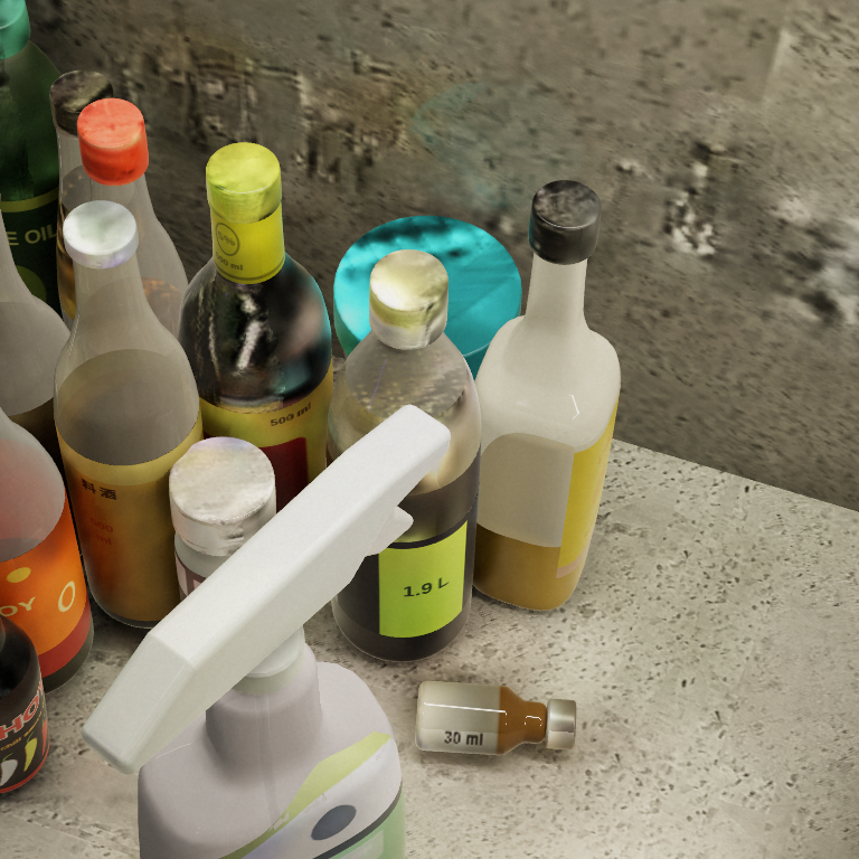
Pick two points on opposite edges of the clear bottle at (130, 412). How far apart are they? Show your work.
Real size ≈ 6.2 cm
Opposite edges: (56, 428), (199, 399)
Size in pixels = √((199 − 56)² + (428 − 399)²) = 146 px
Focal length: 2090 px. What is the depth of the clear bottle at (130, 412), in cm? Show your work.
Distance = focal length × real size / size in pixels = 2090 × 6.2 / 146 = 88.8 cm
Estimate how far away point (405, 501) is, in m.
0.89
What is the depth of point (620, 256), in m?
0.97
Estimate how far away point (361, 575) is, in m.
0.94
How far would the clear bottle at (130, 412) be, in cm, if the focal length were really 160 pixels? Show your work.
Distance = focal length × real size / size in pixels = 160 × 6.2 / 146 = 6.8 cm
